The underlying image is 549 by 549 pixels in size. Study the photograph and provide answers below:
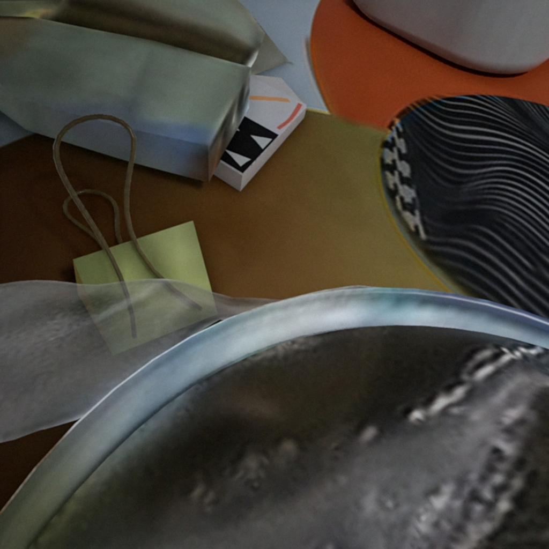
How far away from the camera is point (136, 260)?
165 mm

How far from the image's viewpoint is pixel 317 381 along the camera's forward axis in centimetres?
10.8

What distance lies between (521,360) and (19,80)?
0.20m

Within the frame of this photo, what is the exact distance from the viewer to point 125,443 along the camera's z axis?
3.73 inches

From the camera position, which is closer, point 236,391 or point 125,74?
point 236,391

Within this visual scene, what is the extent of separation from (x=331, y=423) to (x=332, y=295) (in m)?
0.03

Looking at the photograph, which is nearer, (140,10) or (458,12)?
(140,10)

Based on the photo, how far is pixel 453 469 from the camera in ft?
0.30

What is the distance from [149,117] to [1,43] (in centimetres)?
6.8

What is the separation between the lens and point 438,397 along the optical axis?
0.345 feet

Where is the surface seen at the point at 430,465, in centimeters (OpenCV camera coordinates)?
(2.7, 3.3, 9.4)

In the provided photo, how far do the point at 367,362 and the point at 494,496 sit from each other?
3.4cm

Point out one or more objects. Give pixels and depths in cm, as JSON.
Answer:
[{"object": "small white packet", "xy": [284, 112], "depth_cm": 24.2}]

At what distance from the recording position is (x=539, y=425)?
0.299 ft

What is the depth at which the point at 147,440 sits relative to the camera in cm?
9.5

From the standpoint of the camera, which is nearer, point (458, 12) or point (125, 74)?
point (125, 74)

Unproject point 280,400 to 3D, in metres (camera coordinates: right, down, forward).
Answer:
(0.001, 0.024, 0.103)

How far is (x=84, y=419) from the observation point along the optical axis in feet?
0.30
